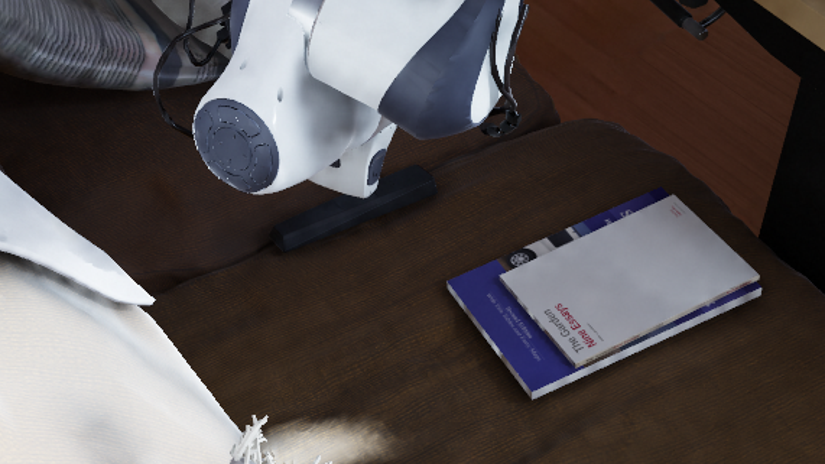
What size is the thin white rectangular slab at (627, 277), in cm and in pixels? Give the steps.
Physical span ≈ 18.8 cm
Endpoints: (536, 322), (716, 235)
Apparent span = √((716 − 536)² + (322 − 235)²) = 200 px
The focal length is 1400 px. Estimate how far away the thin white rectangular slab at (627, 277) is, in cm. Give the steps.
Distance from the camera = focal length × physical span ÷ apparent span = 1400 × 18.8 ÷ 200 = 131.6 cm
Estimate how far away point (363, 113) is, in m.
0.976
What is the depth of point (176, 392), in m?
0.946
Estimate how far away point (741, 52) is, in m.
2.276
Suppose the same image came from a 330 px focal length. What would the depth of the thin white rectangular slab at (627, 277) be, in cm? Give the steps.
Distance from the camera = focal length × physical span ÷ apparent span = 330 × 18.8 ÷ 200 = 31.0 cm
